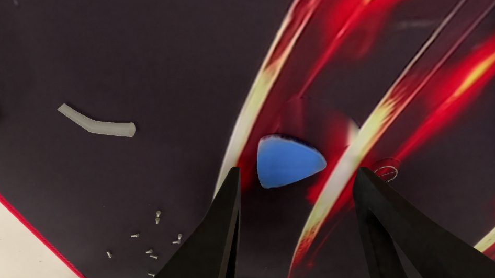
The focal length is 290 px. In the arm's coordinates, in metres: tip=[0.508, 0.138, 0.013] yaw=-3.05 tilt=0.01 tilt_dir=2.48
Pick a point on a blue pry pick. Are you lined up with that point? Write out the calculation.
Blue pry pick: at (287, 157)
Going straight down, the gripper lands at: (295, 162)
Error right in the image ~ -0.004 m
Error up in the image ~ 0.003 m
Image right, in the arm's axes = (cos(yaw), sin(yaw)) = (cos(-3.05), sin(-3.05)) = (-0.996, -0.091)
Image up, in the arm's axes = (-sin(yaw), cos(yaw)) = (0.091, -0.996)
Move = error right * image right + error up * image up = -0.004 * (-0.996, -0.091) + 0.003 * (0.091, -0.996) = (0.004, -0.003) m
Target = tip + move = (0.508, 0.138) + (0.004, -0.003) = (0.512, 0.135) m
Length of the move = sqrt(0.004**2 + (-0.003)**2) = 0.005 m
Lined up (within 0.02 m)? 0.005 < 0.02, so yes
